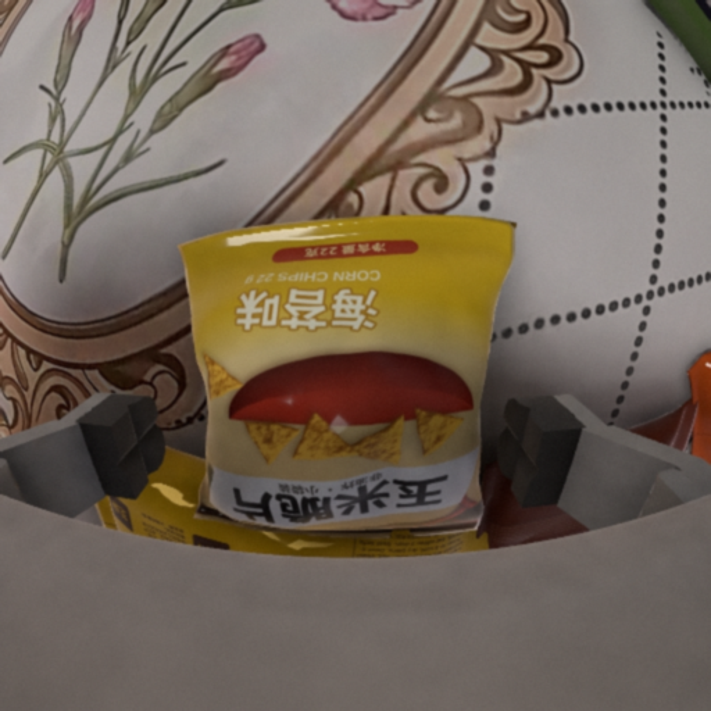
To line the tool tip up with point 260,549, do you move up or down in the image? down
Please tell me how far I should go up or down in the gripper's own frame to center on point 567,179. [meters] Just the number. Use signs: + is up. +0.058
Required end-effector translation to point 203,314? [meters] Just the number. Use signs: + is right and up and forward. [-0.027, +0.023, +0.006]
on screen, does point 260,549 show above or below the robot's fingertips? below
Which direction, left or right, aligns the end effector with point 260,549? left
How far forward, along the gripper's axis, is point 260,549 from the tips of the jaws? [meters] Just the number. 0.006
